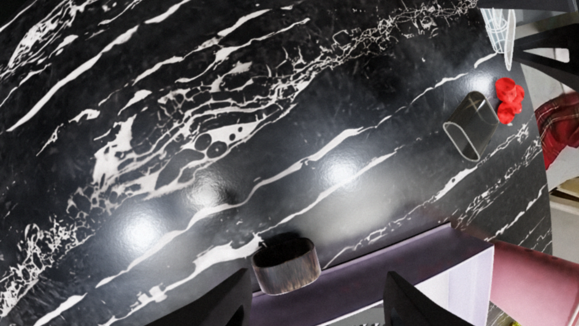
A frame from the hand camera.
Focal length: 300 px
**If I want the fingers aimed exactly at the smoky grey plastic holder at (472, 132), how do I shift them without going forward in millimetres?**
Right: 127 millimeters, up: 33 millimeters.

**If I want the fingers aimed exactly at the pink paper cup at (548, 307), how do I shift them without going forward in millimetres?**
Right: 191 millimeters, down: 80 millimeters.

**If I want the fingers aimed exactly at the clear plastic clip at (506, 31), how do I shift them without going forward in millimetres?**
Right: 140 millimeters, up: 120 millimeters.

**If I want the fingers aimed exactly at the red toy propeller at (510, 90), how do I shift them without going forward in millimetres?**
Right: 180 millimeters, up: 73 millimeters.

**If I want the fingers aimed exactly at the surface at (313, 320), how do I shift them without going forward in millimetres?**
Left: 3 millimeters, down: 64 millimeters.

**If I want the fingers aimed exactly at the surface at (561, 317), how do I shift them without going forward in millimetres?**
Right: 194 millimeters, down: 77 millimeters.

